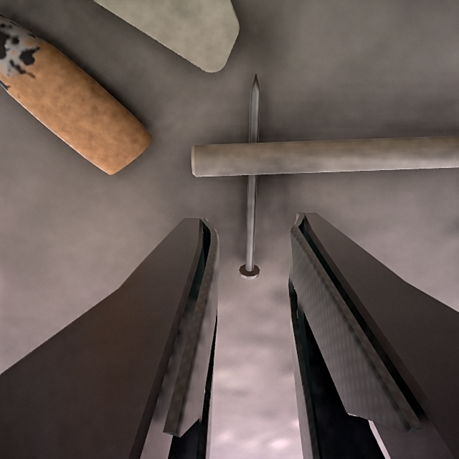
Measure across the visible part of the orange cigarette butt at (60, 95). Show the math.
Physical span ≈ 1.1 cm
Edges: (40, 121), (82, 70)
Span in the image = sqrt((82 - 40)^2 + (121 - 70)^2) = 66 px
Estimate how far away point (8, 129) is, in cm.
9.0
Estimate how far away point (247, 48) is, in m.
0.082
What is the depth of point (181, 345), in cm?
5.5
